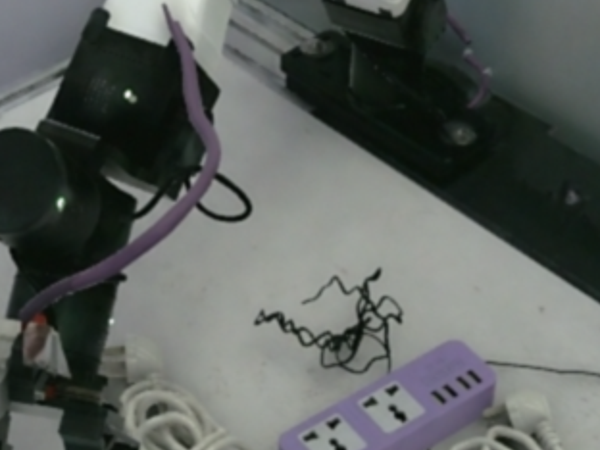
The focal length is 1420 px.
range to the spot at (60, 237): 727 millimeters.
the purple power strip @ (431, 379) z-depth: 978 millimeters.
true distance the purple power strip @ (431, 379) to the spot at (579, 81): 420 millimeters.
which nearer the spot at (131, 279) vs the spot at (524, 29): The spot at (131, 279).
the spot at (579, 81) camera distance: 1286 millimeters.
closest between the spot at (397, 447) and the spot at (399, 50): The spot at (397, 447).
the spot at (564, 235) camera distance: 1133 millimeters.
